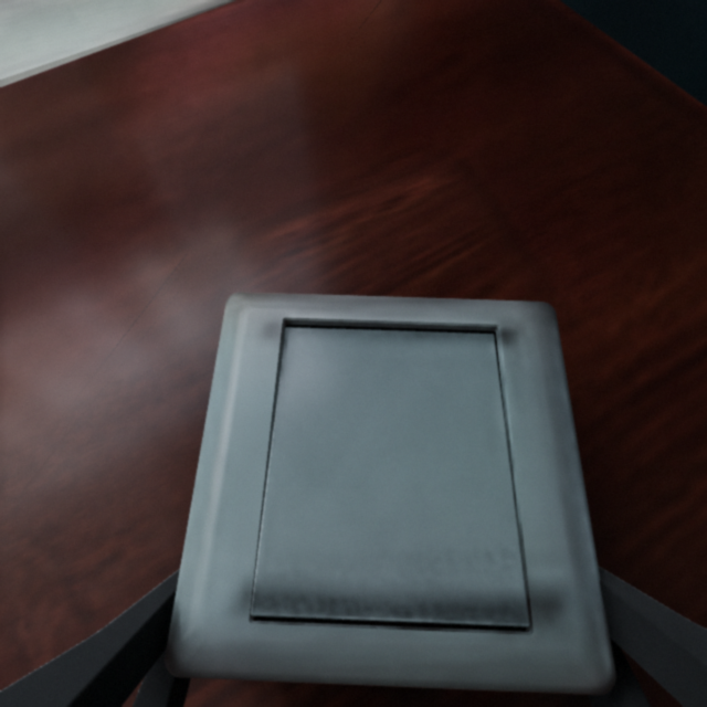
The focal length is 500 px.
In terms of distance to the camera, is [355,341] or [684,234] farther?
[684,234]

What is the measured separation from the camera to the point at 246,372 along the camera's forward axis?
0.118 metres

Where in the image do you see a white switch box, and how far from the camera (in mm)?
(447, 433), 112 mm

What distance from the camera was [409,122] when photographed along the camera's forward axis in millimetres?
239

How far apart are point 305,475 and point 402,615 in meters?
0.033

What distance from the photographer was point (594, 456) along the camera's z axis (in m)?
0.171

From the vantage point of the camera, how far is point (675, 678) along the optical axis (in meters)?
0.079

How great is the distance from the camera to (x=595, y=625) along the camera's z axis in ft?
0.314

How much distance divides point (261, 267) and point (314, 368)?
96 mm

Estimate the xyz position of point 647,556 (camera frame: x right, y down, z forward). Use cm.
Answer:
(9.3, 6.4, 15.8)

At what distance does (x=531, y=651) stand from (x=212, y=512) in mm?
68

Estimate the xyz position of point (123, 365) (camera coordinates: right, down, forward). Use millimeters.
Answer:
(-86, 4, 184)

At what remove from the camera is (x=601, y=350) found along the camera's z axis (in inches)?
7.40

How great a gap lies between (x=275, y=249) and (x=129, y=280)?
0.060 m

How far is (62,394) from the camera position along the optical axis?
0.179 m

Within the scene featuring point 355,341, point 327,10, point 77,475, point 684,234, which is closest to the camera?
point 355,341

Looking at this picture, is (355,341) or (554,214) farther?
(554,214)

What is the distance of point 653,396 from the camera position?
0.180 m
